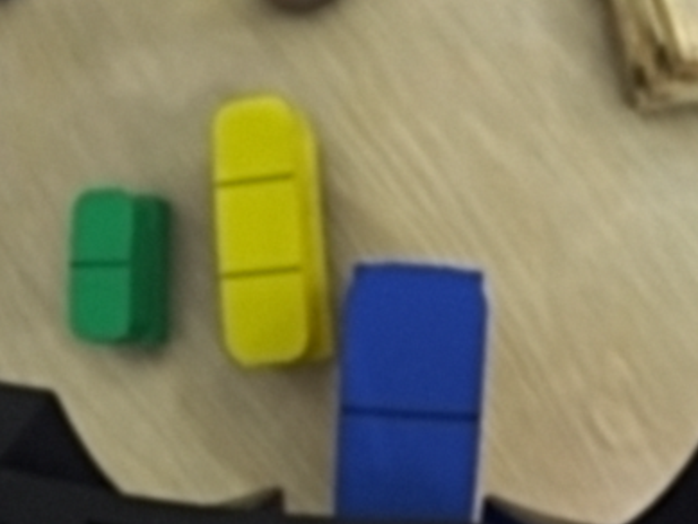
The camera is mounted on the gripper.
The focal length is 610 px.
How long do you think the yellow building block at column 262, row 207 is? (in m) A rough figure will do. Digits only.
0.09
Tell me which of the blue building block at column 442, row 316 and the yellow building block at column 262, row 207 sits nearer to the lens.
blue building block
